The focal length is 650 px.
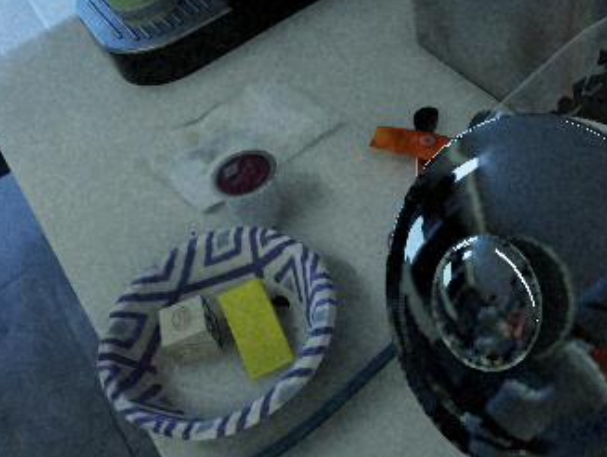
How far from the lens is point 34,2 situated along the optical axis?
2.760 feet

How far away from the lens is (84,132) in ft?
2.08

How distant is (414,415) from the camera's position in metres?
0.37

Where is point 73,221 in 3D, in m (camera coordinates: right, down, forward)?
(-0.191, -0.005, 0.557)

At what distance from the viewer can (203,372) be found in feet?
1.40

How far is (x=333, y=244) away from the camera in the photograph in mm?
466

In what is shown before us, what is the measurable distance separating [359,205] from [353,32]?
222 millimetres

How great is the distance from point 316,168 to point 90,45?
0.36m

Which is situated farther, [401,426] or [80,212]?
[80,212]

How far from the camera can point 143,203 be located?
54.8cm

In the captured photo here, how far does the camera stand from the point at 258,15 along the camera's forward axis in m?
0.65

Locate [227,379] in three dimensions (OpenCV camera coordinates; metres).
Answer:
(-0.048, 0.097, 0.416)

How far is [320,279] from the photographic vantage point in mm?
403

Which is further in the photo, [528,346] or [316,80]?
[316,80]

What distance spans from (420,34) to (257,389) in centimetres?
34.4

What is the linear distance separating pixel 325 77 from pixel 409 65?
0.250 ft

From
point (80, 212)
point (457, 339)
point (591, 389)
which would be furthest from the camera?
point (80, 212)

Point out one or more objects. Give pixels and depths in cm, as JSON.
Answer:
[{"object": "blue cable", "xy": [323, 415], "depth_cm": 36.3}, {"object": "coffee pod", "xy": [244, 179], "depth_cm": 46.7}, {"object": "white napkin", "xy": [283, 110], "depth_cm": 57.1}, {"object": "yellow block", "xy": [262, 353], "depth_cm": 41.3}]
